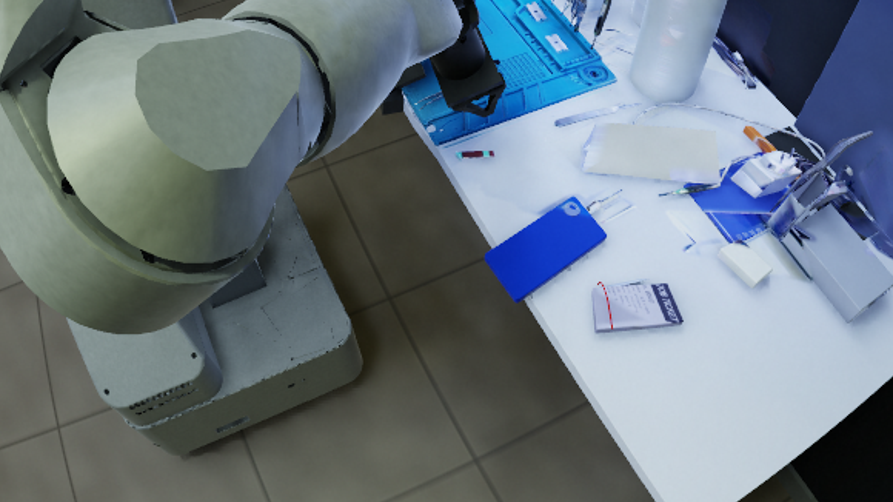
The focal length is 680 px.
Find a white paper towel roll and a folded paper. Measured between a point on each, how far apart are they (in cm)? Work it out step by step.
White paper towel roll: at (664, 76), depth ≈ 95.8 cm
Folded paper: at (676, 147), depth ≈ 88.0 cm
Difference in the image plane ≈ 10.2 cm
Depth difference = 95.8 - 88.0 = 7.8 cm
Total distance = sqrt(difference in the image plane^2 + depth difference^2) = sqrt(10.2^2 + 7.8^2) = 12.8 cm
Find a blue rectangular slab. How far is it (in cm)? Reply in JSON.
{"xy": [550, 256], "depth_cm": 80.0}
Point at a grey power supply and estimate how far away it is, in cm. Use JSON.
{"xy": [821, 247], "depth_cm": 80.9}
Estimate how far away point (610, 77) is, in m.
1.014
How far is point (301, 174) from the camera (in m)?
1.763
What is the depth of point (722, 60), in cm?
107.7
